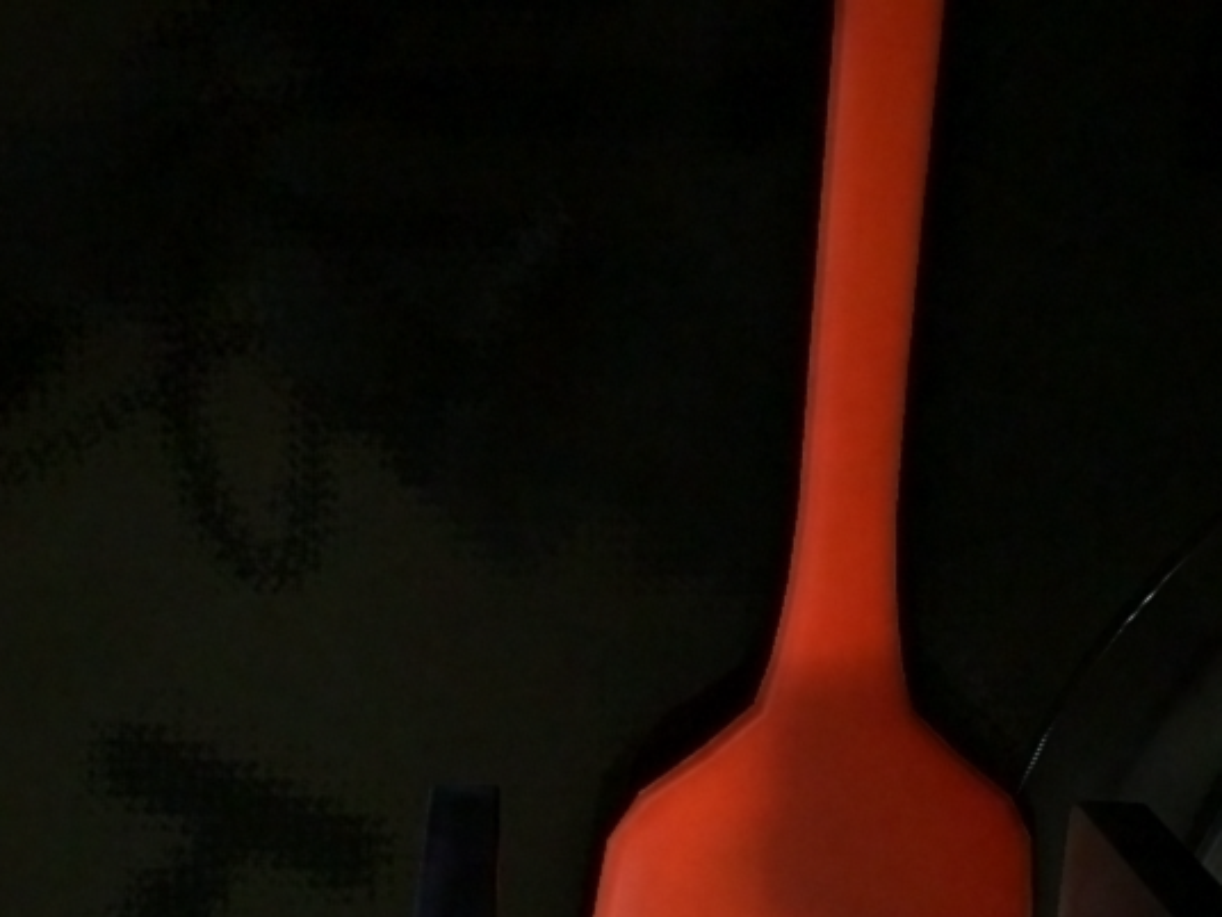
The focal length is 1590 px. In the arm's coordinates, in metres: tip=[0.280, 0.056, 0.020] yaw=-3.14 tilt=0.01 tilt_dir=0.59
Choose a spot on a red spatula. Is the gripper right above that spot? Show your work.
Red spatula: pixel (828, 906)
Going straight down, the gripper lands at: (694, 609)
Error right in the picture ≈ 0.023 m
Error up in the picture ≈ -0.044 m
Picture right, in the arm's axes = (cos(yaw), sin(yaw)) = (cos(-3.14), sin(-3.14)) = (-1.000, -0.002)
Picture up, in the arm's axes = (-sin(yaw), cos(yaw)) = (0.002, -1.000)
Move = error right * picture right + error up * picture up = 0.023 * (-1.000, -0.002) + (-0.044) * (0.002, -1.000) = (-0.023, 0.044) m
Target = tip + move = (0.280, 0.056) + (-0.023, 0.044) = (0.257, 0.100) m
Length of the move = sqrt((-0.023)^2 + 0.044^2) = 0.050 m
Lined up (within 0.02 m)? 0.050 >= 0.02, so no
